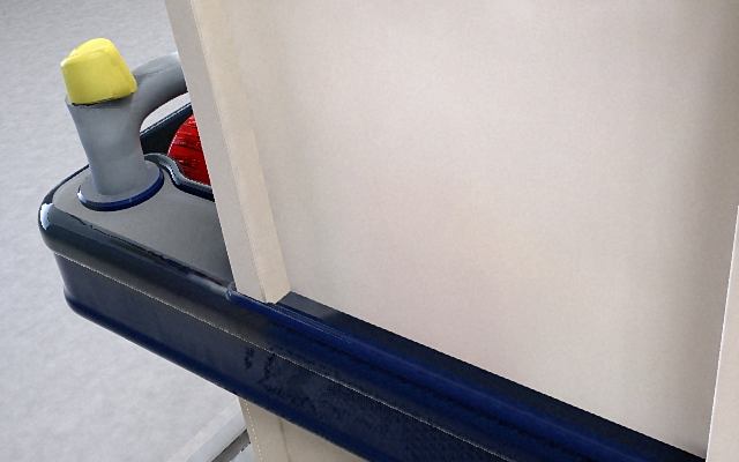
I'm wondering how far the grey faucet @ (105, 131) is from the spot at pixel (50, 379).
Approx. 83.2 cm.
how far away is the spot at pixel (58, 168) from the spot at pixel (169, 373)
Approx. 54.8 cm.
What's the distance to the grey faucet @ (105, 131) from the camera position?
Approx. 33.8 cm.
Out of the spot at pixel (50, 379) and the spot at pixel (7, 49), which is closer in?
The spot at pixel (50, 379).
